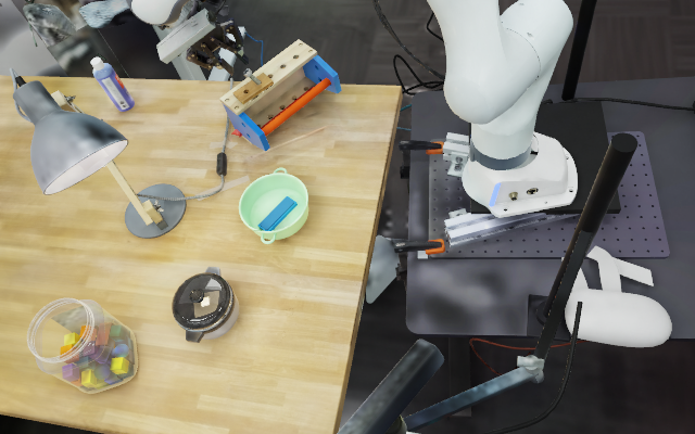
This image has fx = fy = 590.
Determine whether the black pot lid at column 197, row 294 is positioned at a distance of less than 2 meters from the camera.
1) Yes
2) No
1) Yes
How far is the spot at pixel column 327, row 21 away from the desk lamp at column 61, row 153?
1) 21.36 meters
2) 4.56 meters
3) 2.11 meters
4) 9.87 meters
3) 2.11 meters
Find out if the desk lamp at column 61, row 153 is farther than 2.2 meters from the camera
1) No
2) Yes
1) No
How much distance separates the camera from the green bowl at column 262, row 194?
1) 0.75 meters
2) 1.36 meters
2) 1.36 meters
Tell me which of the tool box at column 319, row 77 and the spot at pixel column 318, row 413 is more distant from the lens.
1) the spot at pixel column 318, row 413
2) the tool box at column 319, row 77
2) the tool box at column 319, row 77
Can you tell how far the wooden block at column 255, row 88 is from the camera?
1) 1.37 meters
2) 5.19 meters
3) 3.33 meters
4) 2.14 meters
1) 1.37 meters
